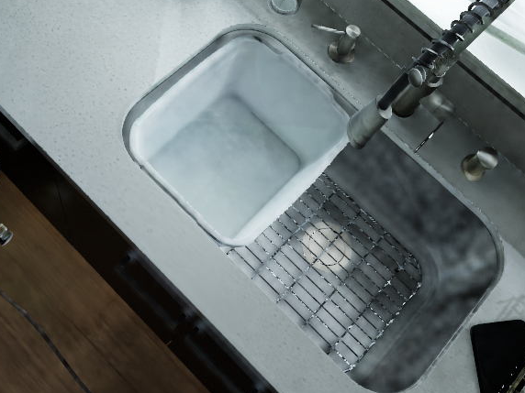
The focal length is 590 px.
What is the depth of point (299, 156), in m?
1.319
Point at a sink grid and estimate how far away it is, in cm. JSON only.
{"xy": [329, 345], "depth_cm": 118.1}
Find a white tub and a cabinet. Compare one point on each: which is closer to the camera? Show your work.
White tub: at (231, 118), depth: about 133.7 cm
Cabinet: at (151, 301), depth: about 117.0 cm
Depths: 117.0 < 133.7
Answer: cabinet
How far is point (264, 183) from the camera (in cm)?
128.9
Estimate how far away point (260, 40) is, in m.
1.195
